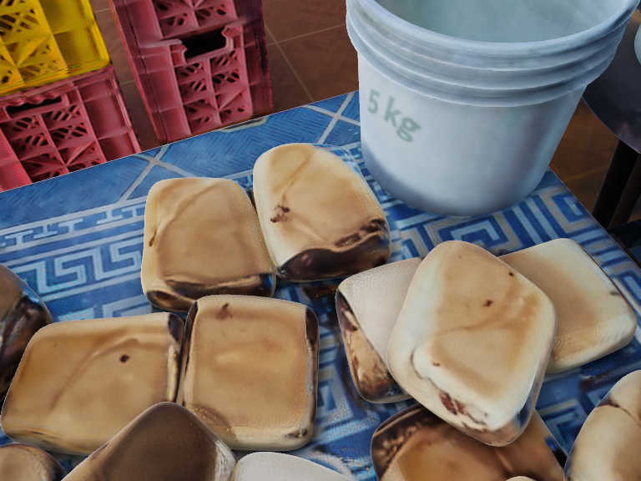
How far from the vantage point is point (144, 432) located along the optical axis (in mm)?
351

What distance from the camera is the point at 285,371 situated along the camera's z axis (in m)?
0.416

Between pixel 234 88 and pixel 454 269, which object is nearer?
pixel 454 269

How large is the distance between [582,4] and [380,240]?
0.255 meters

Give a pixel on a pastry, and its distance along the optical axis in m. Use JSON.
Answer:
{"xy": [234, 255], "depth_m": 0.472}

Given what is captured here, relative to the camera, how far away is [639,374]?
397 mm

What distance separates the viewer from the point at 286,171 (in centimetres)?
51.1

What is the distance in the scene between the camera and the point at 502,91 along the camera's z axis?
1.332ft

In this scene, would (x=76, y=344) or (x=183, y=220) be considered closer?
(x=76, y=344)

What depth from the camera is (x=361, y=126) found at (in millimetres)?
542

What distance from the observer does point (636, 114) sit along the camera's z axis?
1.669 ft

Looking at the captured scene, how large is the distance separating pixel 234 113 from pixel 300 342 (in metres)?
1.303

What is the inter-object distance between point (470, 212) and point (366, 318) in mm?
153

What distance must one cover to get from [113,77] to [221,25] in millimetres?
281

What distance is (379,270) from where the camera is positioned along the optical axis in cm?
46.3

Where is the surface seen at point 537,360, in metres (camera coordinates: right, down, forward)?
(0.134, 0.074, 0.370)

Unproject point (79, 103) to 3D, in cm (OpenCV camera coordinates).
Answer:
(-56.0, -32.0, 139.5)

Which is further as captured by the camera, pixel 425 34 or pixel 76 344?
pixel 76 344
